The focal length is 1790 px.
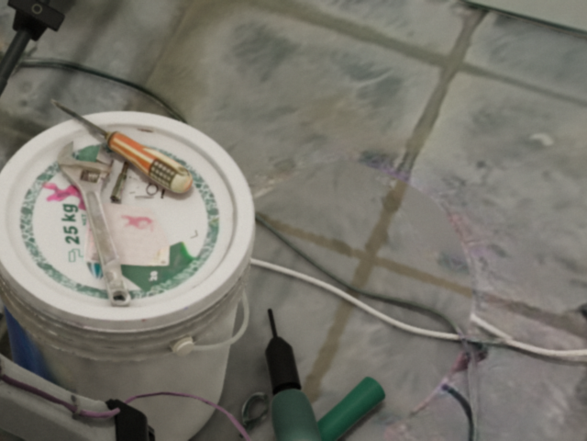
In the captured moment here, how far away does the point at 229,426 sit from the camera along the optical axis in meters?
2.29

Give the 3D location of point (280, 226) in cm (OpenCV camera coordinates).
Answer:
(-1.9, 0.8, 249.2)

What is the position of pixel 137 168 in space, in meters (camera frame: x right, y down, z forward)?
(-0.185, -0.061, 2.118)

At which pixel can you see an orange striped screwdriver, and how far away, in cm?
(161, 172), 207.7 cm

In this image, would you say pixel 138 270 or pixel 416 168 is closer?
pixel 138 270

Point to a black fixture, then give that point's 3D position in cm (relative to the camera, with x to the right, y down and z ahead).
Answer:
(36, 12), at (-32.8, -26.5, 228.1)

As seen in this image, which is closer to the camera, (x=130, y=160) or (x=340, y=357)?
(x=130, y=160)

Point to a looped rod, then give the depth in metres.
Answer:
(254, 422), 2.283 metres

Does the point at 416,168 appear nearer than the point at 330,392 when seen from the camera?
No

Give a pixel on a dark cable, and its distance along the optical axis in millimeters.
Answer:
[473,430], 2304 millimeters

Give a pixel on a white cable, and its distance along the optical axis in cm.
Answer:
[392, 322], 239.8 cm

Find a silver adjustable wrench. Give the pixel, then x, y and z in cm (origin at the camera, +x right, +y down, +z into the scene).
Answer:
(113, 277), at (-20.1, 6.3, 199.8)

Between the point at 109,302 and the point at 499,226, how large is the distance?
0.73 meters

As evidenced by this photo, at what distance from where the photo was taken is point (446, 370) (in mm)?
2365

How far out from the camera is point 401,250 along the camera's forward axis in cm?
248.3

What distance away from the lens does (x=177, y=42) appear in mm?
2692

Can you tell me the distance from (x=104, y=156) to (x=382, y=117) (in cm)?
63.9

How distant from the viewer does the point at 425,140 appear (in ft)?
8.57

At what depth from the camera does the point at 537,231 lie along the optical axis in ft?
8.28

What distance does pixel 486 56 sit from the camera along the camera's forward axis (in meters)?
2.73

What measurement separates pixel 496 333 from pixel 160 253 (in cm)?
57.2

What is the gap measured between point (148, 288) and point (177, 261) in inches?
2.00

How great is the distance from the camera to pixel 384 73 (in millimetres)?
2687
